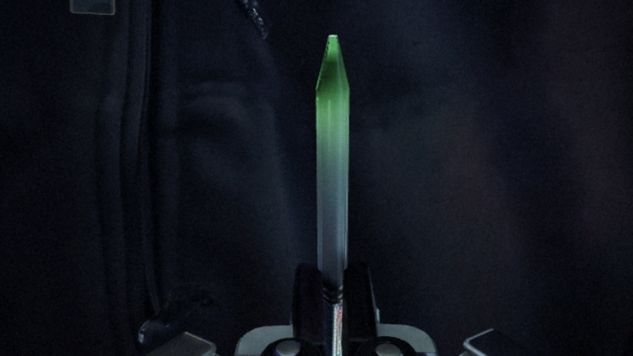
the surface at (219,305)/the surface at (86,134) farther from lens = surface at (219,305)
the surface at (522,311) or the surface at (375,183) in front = surface at (375,183)
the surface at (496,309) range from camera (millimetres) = 203
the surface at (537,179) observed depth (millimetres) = 183
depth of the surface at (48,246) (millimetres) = 194
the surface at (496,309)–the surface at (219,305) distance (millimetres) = 93
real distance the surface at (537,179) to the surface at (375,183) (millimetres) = 50
